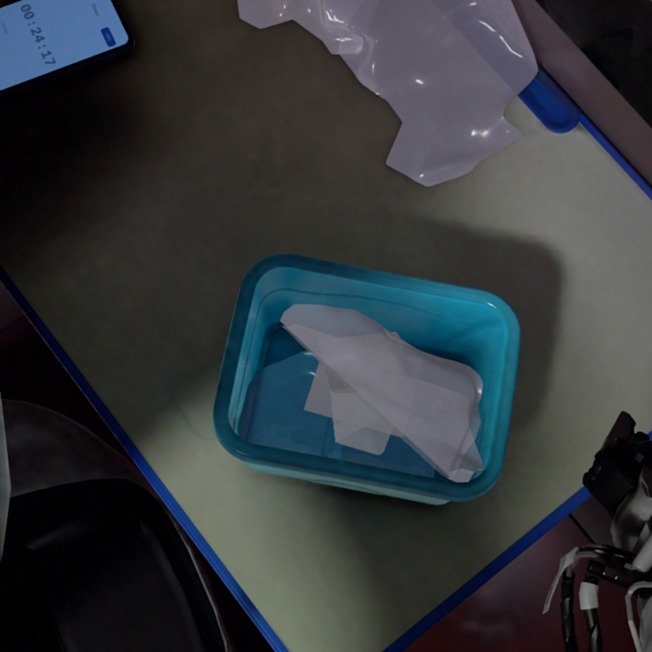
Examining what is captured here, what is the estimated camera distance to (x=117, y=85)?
1.00 metres

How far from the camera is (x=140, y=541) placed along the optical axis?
1.42m

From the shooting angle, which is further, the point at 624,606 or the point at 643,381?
the point at 624,606

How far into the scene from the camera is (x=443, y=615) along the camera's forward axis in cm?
87.6

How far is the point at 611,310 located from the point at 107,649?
0.72 metres

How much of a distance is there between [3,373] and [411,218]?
2.955ft

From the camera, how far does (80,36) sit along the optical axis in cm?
100.1

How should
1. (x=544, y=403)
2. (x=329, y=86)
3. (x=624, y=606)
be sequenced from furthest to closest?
(x=624, y=606) → (x=329, y=86) → (x=544, y=403)

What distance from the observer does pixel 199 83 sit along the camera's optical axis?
100.4cm

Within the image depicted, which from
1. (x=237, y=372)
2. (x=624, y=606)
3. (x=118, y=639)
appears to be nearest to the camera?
(x=237, y=372)

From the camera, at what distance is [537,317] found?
37.45 inches

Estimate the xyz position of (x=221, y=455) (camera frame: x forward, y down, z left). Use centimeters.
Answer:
(90.5, 9.4, 7.6)

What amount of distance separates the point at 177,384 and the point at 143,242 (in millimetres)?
117

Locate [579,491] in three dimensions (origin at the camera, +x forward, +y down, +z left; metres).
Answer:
(0.909, 0.121, -0.184)

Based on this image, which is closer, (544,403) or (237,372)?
(237,372)

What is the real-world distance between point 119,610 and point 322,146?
2.133ft

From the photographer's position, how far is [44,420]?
135.9cm

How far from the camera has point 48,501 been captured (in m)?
1.32

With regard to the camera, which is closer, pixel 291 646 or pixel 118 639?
pixel 291 646

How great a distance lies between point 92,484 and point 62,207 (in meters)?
0.46

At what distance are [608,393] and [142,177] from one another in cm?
39.3

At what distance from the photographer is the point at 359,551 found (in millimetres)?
887

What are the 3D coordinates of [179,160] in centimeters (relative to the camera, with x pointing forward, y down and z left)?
(98.1, -13.0, 11.5)
